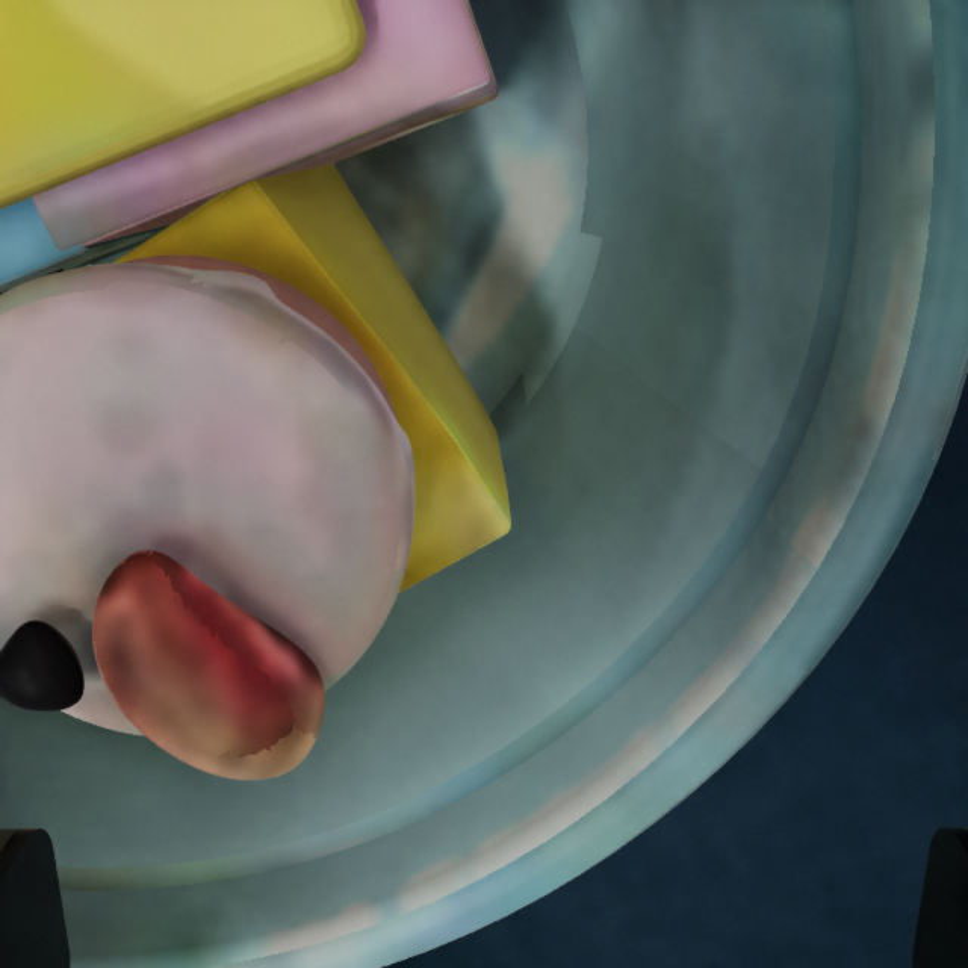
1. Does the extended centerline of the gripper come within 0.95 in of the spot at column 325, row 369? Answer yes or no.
No.
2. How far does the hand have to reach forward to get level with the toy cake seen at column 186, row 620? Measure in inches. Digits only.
1.0
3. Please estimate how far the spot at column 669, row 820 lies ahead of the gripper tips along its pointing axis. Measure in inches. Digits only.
5.3
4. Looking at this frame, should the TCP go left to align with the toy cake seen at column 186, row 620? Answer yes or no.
Yes.
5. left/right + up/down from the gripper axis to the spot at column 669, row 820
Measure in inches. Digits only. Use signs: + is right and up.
[1.8, -3.7]
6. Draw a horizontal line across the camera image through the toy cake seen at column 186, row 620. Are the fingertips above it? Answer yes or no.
No.
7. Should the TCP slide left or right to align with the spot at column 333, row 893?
left
